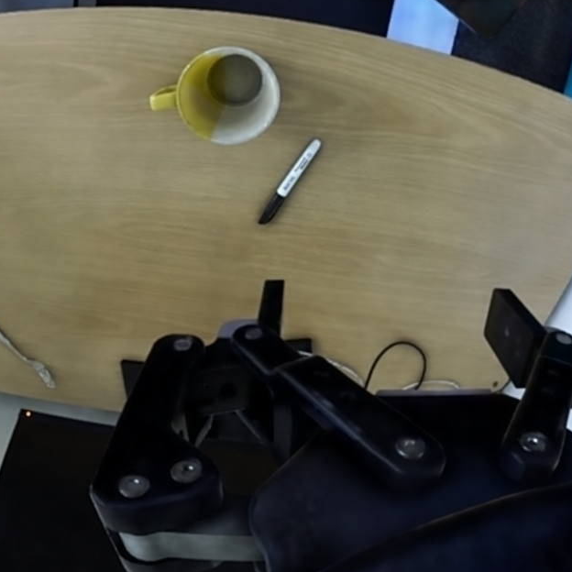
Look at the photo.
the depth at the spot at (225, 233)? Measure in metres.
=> 0.619
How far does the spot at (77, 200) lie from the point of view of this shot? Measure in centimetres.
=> 57.8
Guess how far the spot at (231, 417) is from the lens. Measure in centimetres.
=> 85.8
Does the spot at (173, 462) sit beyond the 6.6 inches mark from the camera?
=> no
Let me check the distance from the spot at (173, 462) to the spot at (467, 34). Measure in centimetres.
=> 78.0
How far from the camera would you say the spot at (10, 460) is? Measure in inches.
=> 23.2
